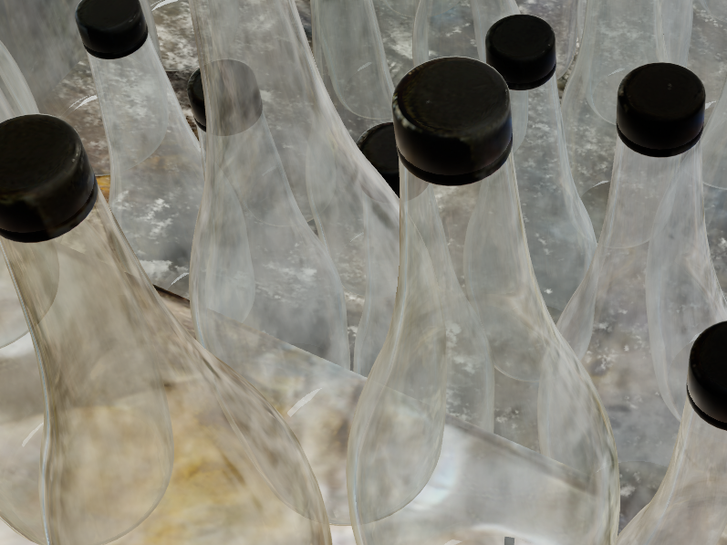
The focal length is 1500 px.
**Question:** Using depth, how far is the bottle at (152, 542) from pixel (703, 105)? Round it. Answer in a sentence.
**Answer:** In the real scene, the bottle at (152, 542) and pixel (703, 105) are separated by 23 centimetres, point to point.

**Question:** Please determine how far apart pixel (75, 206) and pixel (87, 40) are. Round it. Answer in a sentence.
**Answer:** Pixel (75, 206) and pixel (87, 40) sit about 31 centimetres from each other.

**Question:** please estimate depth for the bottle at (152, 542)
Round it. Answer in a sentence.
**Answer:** Judging by eye, the bottle at (152, 542) is 46 centimetres from the camera.

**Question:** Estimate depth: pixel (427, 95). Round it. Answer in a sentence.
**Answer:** The camera is separated from pixel (427, 95) by 37 centimetres.

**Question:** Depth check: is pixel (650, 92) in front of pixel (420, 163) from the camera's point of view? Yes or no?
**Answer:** no

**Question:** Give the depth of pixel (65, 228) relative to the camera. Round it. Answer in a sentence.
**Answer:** The distance between the lens and pixel (65, 228) is 38 centimetres.

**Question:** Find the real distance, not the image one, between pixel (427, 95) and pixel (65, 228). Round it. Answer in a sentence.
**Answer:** Pixel (427, 95) and pixel (65, 228) sit about 10 centimetres from each other.

